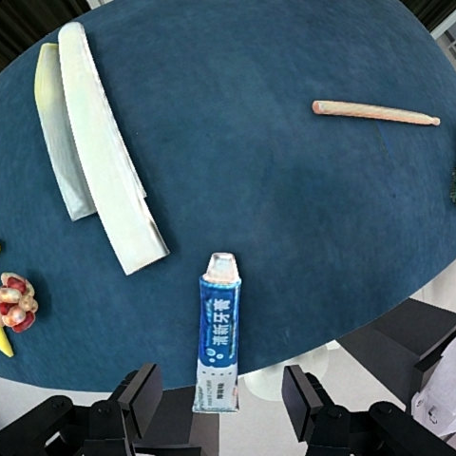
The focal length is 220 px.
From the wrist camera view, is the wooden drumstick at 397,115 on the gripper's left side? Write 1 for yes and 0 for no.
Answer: 0
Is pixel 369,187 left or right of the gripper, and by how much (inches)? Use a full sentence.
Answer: Measured sideways from the fingers, the position of pixel 369,187 is 6.2 in to the right.
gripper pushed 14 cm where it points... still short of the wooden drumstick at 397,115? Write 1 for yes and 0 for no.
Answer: 0
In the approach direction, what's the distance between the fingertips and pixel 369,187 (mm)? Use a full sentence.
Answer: Pixel 369,187 lies ahead of the gripper tips, along the gripper axis, by 105 mm.
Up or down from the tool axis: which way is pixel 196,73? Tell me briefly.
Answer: Shift up.
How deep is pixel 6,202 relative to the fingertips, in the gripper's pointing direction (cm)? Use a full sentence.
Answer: Pixel 6,202 lies ahead of the gripper tips, along the gripper axis, by 9.3 cm.
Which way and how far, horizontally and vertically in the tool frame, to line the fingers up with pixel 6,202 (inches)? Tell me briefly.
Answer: Move 12.0 in to the left and 4.7 in up.
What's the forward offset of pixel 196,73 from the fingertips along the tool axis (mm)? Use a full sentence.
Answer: In the pointing direction, the distance still to close between the jaws and pixel 196,73 is 95 mm.
